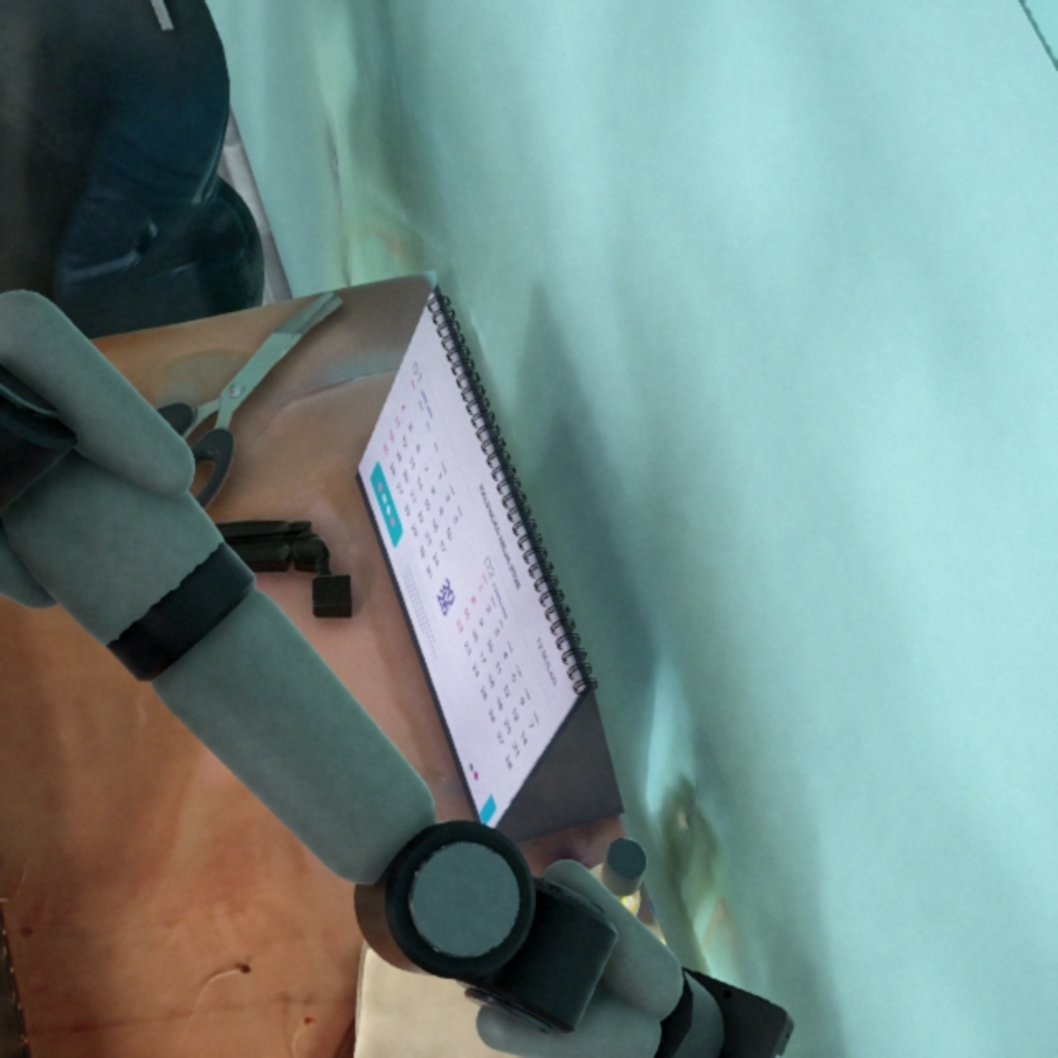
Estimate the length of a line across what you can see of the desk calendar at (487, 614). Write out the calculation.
Actual size ≈ 27.3 cm
Edges: (401, 364), (562, 829)
Size in pixels = √((562 - 401)² + (829 - 364)²) = 492 px
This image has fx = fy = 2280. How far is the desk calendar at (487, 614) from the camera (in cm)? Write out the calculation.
Distance from the camera = focal length · actual size / size in pixels = 2280 · 27.3 / 492 = 126.5 cm
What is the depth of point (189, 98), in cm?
140.8
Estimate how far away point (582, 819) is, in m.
1.271
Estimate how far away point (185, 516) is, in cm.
91.0
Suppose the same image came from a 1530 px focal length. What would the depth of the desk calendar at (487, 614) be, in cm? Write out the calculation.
Distance from the camera = focal length · actual size / size in pixels = 1530 · 27.3 / 492 = 84.9 cm
